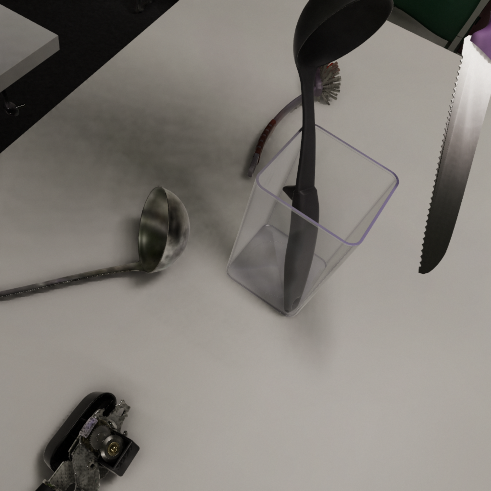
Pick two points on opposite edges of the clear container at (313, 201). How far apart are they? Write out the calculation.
True size ≈ 18.6 cm
Edges: (254, 295), (349, 145)
Size in pixels = √((349 - 254)² + (295 - 145)²) = 178 px
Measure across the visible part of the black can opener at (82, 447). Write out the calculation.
True size ≈ 6.5 cm
Edges: (58, 429), (120, 476)
Size in pixels = √((120 - 58)² + (476 - 429)²) = 78 px
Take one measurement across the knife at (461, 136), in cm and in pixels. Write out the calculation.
True size ≈ 20.8 cm
Edges: (433, 268), (486, 26)
Size in pixels = √((486 - 433)² + (268 - 26)²) = 248 px
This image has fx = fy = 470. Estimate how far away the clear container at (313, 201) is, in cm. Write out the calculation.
Depth = focal length · true size / size in pixels = 470 · 18.6 / 178 = 49.1 cm
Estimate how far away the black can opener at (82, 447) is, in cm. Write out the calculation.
Depth = focal length · true size / size in pixels = 470 · 6.5 / 78 = 39.2 cm
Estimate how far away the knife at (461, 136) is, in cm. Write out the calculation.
Depth = focal length · true size / size in pixels = 470 · 20.8 / 248 = 39.4 cm
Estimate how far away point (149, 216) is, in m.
0.529
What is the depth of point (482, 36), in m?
0.398
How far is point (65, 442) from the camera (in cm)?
40.3
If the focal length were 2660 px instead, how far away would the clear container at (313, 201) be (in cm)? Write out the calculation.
Depth = focal length · true size / size in pixels = 2660 · 18.6 / 178 = 278.0 cm
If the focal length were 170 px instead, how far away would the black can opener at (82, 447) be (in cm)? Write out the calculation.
Depth = focal length · true size / size in pixels = 170 · 6.5 / 78 = 14.2 cm
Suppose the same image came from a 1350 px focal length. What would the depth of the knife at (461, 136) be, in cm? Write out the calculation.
Depth = focal length · true size / size in pixels = 1350 · 20.8 / 248 = 113.2 cm
